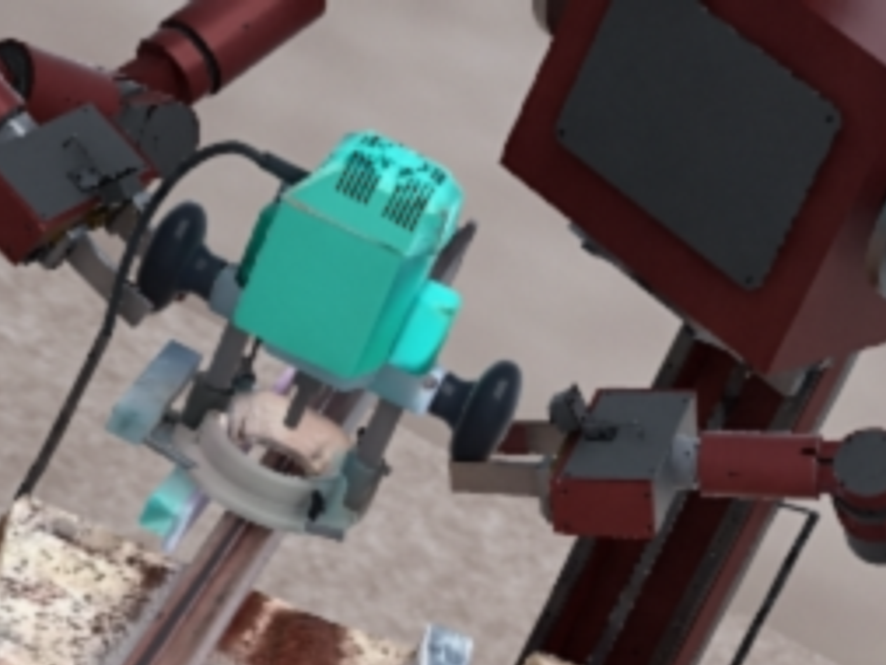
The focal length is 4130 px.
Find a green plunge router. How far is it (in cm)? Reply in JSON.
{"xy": [309, 306], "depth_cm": 290.9}
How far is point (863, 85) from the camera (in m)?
3.107
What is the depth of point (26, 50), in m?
3.129
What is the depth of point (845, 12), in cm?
314.4
